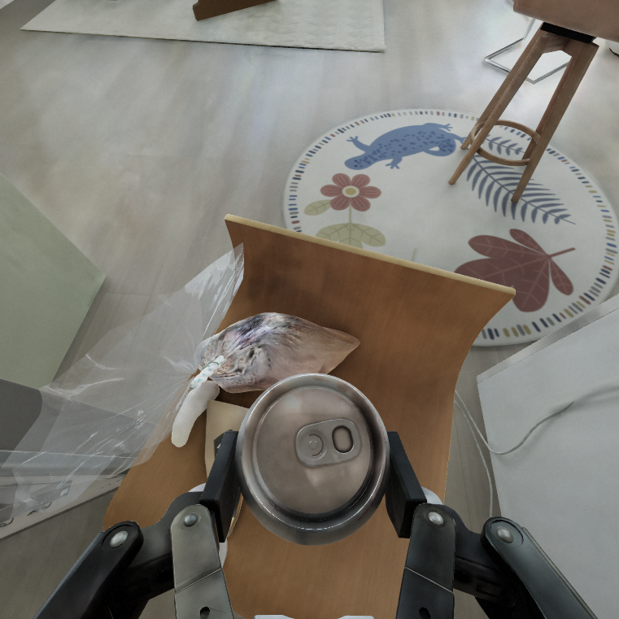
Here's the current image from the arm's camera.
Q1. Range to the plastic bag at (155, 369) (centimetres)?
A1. 18.7

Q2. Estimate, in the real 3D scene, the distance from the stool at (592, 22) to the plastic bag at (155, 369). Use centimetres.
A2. 143.0

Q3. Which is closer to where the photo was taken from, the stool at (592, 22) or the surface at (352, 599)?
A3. surface at (352, 599)

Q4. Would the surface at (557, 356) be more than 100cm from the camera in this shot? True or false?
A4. False.

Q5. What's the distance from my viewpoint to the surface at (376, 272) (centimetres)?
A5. 35.9

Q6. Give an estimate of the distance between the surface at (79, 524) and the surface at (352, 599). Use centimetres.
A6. 90.3

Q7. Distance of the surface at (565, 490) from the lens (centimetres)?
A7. 61.3

